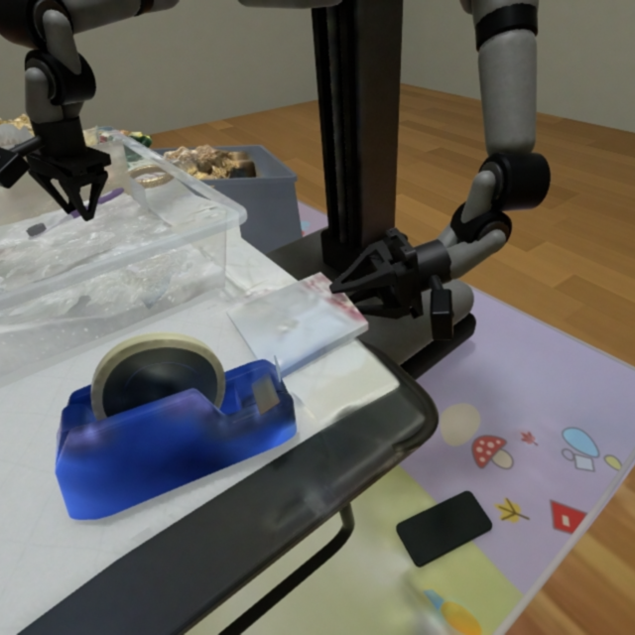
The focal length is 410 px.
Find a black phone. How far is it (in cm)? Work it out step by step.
Location: (442, 525)
Edges: (405, 547), (481, 507)
Span in the image = √((481 − 405)² + (547 − 507)²) = 86 px
True span ≈ 14.9 cm
Depth = focal length × true span ÷ span in the image = 410 × 14.9 ÷ 86 = 71.0 cm
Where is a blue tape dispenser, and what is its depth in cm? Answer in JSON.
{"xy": [179, 415], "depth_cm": 28.6}
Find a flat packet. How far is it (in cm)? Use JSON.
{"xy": [284, 326], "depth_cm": 45.5}
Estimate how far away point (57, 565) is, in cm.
28.4
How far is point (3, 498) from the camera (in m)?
0.323
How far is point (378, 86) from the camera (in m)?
0.675
